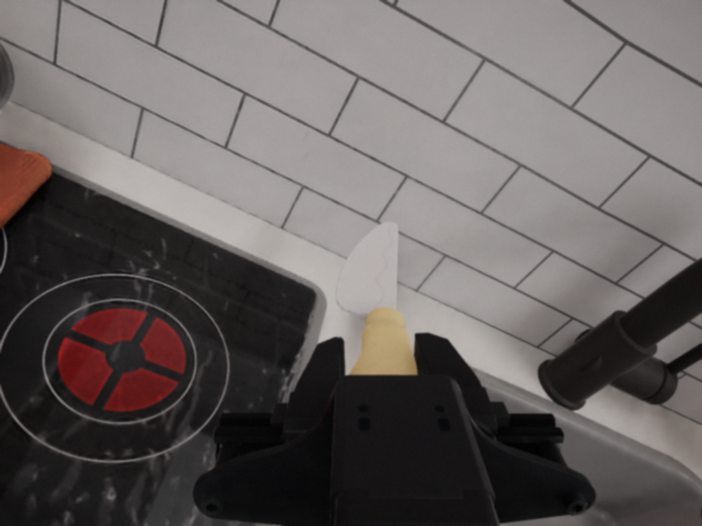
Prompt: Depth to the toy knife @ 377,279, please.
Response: 23.7 cm

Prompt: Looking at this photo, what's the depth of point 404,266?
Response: 33.5 cm

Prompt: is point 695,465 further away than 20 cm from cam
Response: Yep

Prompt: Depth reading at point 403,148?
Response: 28.1 cm

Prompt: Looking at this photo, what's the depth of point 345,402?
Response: 11.0 cm

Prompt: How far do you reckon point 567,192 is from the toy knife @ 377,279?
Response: 12.6 cm

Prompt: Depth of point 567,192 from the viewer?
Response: 28.4 cm

